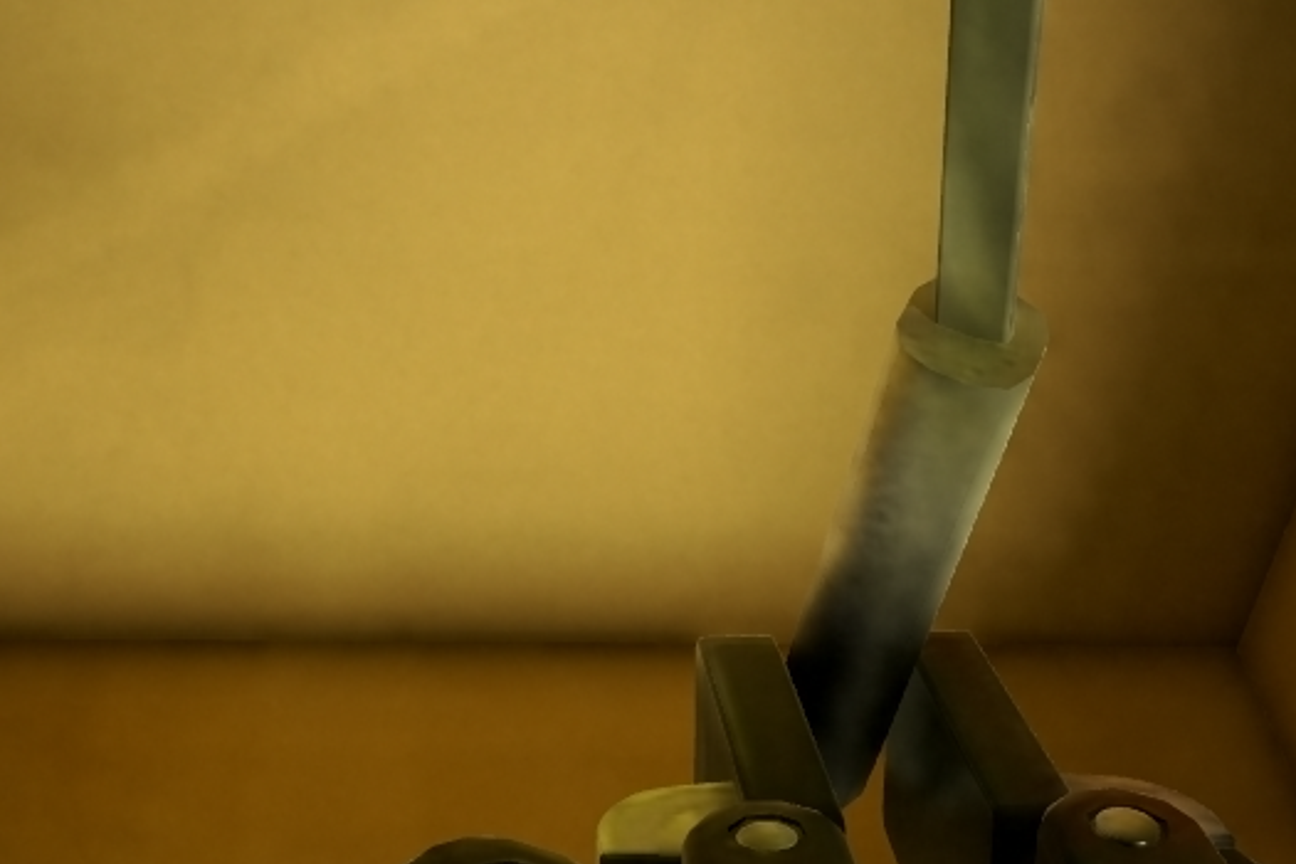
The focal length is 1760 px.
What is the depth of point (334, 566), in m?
0.445
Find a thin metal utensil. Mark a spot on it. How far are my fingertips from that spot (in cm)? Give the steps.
Where the fingertips would meet: at (828, 723), depth ≈ 17.1 cm
Thin metal utensil: at (939, 440), depth ≈ 13.5 cm
Forward = object depth - fingertip depth = 13.5 - 17.1 = -3.6 cm
Right of the fingertips ≈ 0.3 cm
Down from the fingertips ≈ -2.5 cm
Total distance = sqrt(forward^2 + right^2 + down^2) = sqrt((-3.6)^2 + 0.3^2 + (-2.5)^2) = 4.4 cm
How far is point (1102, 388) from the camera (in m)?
0.416
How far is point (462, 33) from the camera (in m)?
0.351
